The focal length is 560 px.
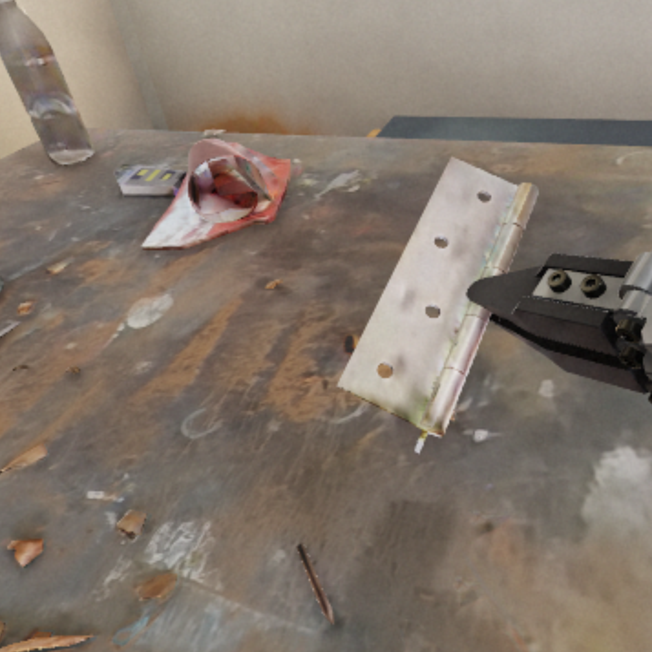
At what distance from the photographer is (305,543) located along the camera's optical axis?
310mm

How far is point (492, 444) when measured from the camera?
1.101 ft

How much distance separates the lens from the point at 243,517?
1.081 feet

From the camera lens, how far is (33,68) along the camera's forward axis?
769 millimetres

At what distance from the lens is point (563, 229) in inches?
19.96

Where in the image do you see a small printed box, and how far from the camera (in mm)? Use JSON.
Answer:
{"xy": [134, 178], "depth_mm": 716}

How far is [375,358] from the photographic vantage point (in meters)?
0.176

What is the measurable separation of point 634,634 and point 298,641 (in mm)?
151

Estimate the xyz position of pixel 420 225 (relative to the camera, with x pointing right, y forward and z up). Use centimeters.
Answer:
(3.4, 19.5, 3.6)

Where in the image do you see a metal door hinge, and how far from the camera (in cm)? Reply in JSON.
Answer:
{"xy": [477, 231], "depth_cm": 19.4}

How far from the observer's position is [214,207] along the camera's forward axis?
2.098 feet

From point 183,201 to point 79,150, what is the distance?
28.0cm

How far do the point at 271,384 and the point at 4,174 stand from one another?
672 millimetres

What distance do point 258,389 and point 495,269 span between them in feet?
0.842

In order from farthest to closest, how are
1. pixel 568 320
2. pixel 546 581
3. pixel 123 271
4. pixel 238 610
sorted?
pixel 123 271
pixel 238 610
pixel 546 581
pixel 568 320

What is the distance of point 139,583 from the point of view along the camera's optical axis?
1.019 feet

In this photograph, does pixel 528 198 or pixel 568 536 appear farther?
pixel 568 536

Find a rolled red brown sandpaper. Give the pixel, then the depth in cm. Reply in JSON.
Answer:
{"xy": [227, 207], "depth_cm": 63.4}

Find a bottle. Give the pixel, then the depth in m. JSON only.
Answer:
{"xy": [26, 73], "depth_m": 0.770}

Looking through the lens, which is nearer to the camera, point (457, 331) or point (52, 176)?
point (457, 331)

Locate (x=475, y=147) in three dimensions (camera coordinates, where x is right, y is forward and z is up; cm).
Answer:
(19.0, 68.6, 22.6)
